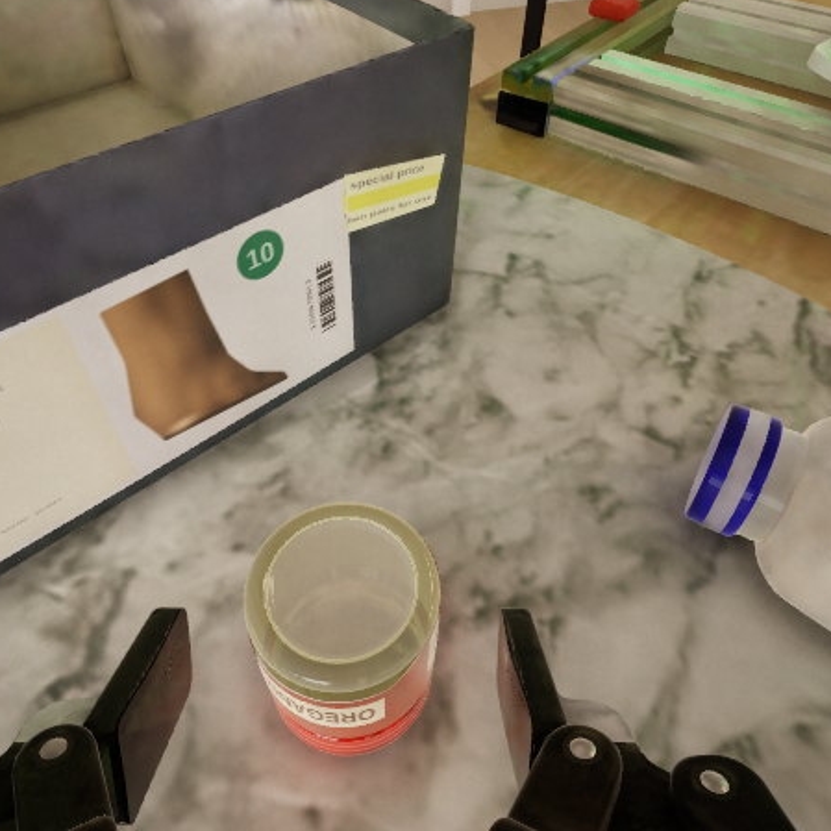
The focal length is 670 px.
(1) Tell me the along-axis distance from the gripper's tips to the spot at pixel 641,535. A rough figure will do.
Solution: about 5 centimeters
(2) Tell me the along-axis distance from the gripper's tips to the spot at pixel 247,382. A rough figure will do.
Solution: about 8 centimeters
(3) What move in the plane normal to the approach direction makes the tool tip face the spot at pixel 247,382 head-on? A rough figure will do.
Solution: left by 4 centimeters / up by 4 centimeters
